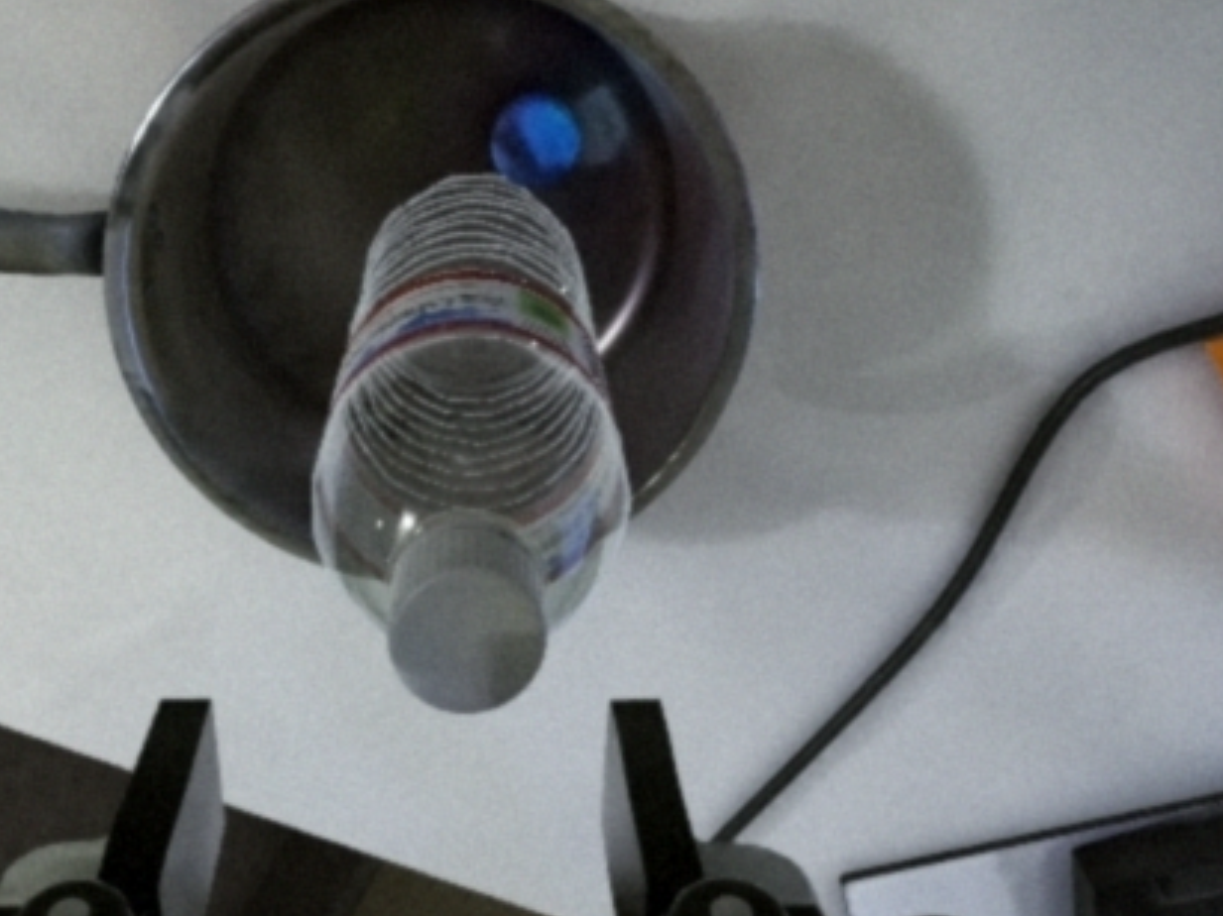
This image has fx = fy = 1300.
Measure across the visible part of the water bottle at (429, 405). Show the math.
Real size ≈ 5.9 cm
Opposite edges: (330, 403), (612, 409)
Apparent size = sqrt((612 - 330)^2 + (409 - 403)^2) = 282 px
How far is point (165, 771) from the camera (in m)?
0.156
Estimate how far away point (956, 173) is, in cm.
37.2
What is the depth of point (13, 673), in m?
0.463
